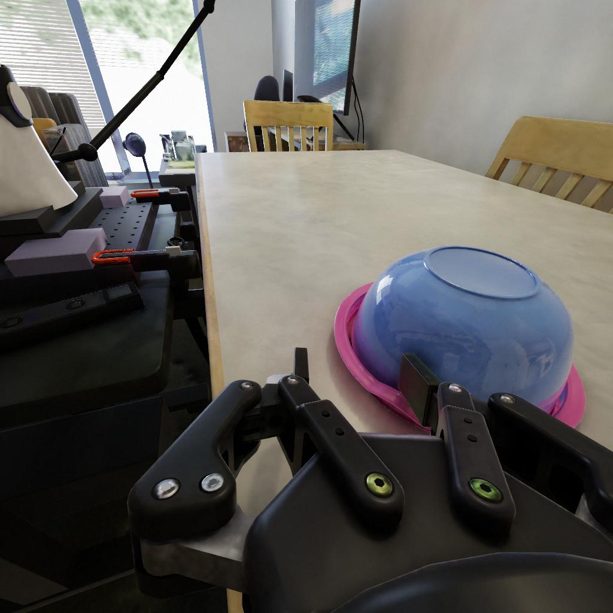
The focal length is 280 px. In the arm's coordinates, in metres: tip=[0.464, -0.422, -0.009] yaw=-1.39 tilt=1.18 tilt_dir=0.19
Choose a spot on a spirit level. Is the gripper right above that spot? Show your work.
Spirit level: at (55, 322)
Where the gripper would land: (345, 402)
Offset right in the image: about -0.257 m
Offset up in the image: about 0.079 m
Image right, in the arm's axes = (cos(yaw), sin(yaw)) = (cos(-1.39), sin(-1.39)) = (0.180, -0.984)
Image up, in the arm's axes = (-sin(yaw), cos(yaw)) = (0.984, 0.180)
Move = offset right * image right + offset up * image up = -0.257 * (0.180, -0.984) + 0.079 * (0.984, 0.180) = (0.031, 0.267) m
Target = tip + move = (0.464, -0.422) + (0.031, 0.267) = (0.495, -0.155) m
Distance to move = sqrt(0.031^2 + 0.267^2) = 0.269 m
Lined up (within 0.02 m)? 0.269 >= 0.02, so no
